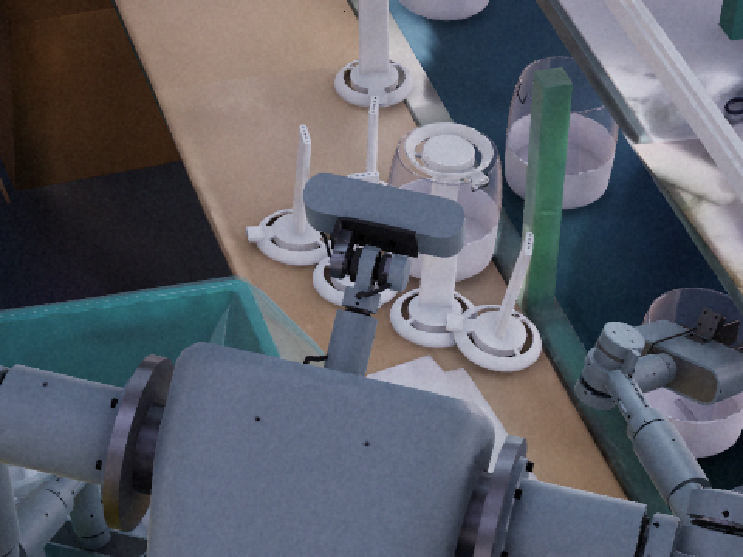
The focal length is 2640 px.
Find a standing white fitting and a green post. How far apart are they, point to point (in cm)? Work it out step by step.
Standing white fitting: at (429, 325), depth ≈ 348.2 cm
Green post: at (548, 181), depth ≈ 338.3 cm
Gap in the image plane ≈ 24.2 cm
Depth gap = 348.2 - 338.3 = 9.9 cm
Distance = sqrt(gap in the image plane^2 + depth gap^2) = sqrt(24.2^2 + 9.9^2) = 26.1 cm
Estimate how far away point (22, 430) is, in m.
2.435
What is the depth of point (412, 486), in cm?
234.7
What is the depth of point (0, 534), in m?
2.654
